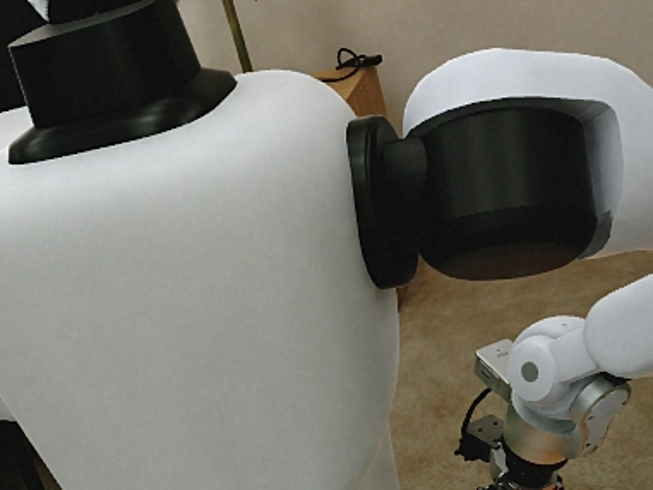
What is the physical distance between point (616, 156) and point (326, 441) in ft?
0.745

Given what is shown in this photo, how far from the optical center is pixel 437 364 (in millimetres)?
2014

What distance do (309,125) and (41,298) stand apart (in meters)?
0.177

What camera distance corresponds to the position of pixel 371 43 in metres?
2.475

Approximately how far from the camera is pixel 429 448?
69.35 inches

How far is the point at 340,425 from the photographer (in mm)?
642

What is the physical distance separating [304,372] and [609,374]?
0.459 m

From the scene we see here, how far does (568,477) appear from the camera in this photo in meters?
1.603

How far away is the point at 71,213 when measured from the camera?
58.1cm

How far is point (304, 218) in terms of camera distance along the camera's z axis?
1.918 feet

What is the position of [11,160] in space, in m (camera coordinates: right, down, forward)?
(-0.187, -0.051, 0.642)

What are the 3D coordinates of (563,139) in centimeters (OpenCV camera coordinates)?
(12.8, -5.7, 62.3)

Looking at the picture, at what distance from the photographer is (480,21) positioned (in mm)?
2409

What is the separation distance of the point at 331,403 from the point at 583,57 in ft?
0.795

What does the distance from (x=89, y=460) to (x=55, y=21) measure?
268 millimetres

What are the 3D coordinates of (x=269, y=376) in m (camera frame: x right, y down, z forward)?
(-0.031, 0.073, 0.607)

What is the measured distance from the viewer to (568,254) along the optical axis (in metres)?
0.637
